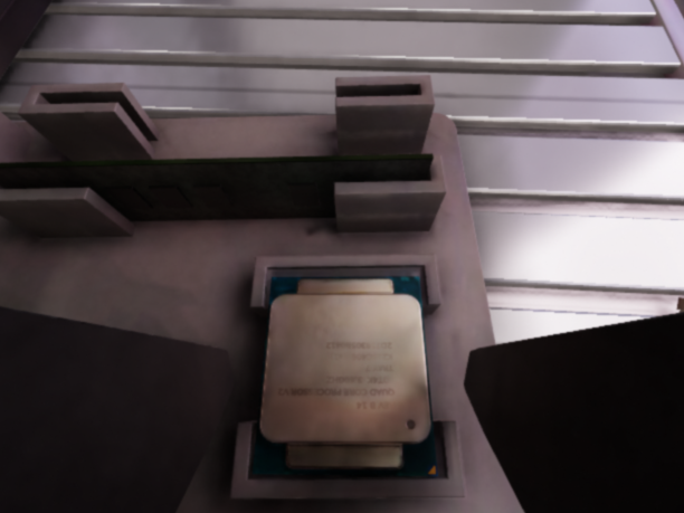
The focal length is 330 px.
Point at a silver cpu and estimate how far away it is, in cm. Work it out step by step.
Location: (367, 354)
Edge pixels: (345, 277), (345, 475)
Span in the image = 475 − 277 = 198 px
Physical span ≈ 5.1 cm
Distance from the camera = focal length × physical span ÷ span in the image = 330 × 5.1 ÷ 198 = 8.5 cm
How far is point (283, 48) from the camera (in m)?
0.174
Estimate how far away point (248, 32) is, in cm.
17.9
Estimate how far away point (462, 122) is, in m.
0.155
